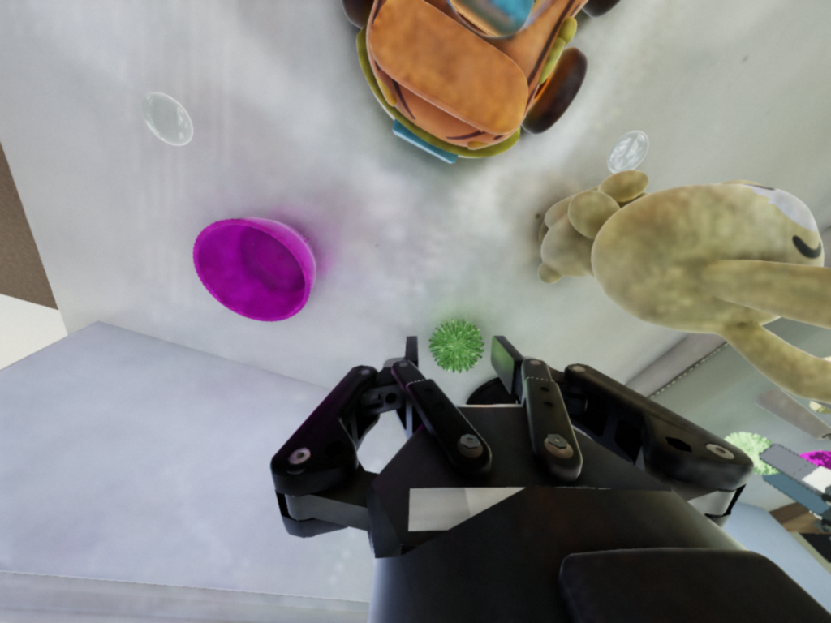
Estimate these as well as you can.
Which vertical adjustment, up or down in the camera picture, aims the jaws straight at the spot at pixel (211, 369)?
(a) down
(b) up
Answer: (a)
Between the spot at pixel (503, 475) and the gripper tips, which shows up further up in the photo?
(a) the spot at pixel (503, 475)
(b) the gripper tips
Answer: (b)
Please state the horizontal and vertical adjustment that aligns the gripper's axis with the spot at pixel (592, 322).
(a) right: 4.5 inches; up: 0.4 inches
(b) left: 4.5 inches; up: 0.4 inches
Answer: (a)
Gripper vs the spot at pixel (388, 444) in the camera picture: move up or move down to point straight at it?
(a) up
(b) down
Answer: (b)
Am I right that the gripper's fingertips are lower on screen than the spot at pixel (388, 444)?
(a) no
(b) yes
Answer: (a)
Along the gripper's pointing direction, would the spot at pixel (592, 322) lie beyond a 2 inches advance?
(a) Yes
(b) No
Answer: (b)
